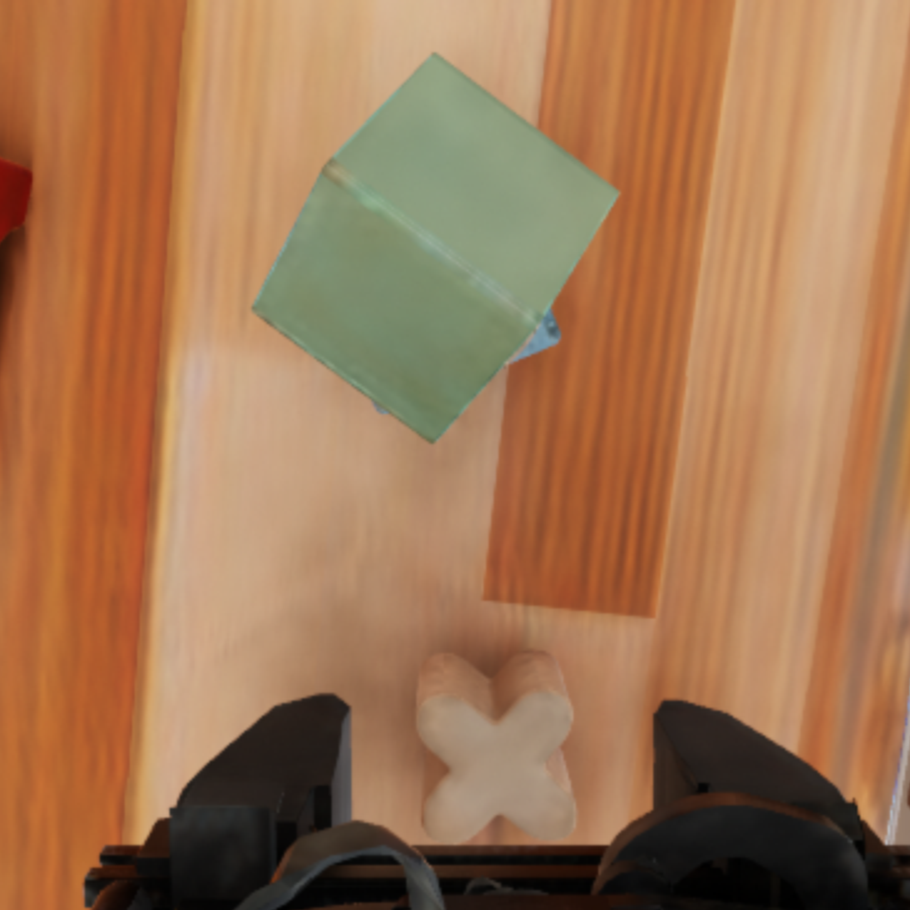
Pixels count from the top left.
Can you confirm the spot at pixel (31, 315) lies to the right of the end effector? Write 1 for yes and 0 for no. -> 0
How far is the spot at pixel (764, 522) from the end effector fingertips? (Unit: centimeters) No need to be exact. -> 7 centimeters.
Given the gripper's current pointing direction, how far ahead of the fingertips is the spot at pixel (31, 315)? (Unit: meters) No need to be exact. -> 0.04 meters.
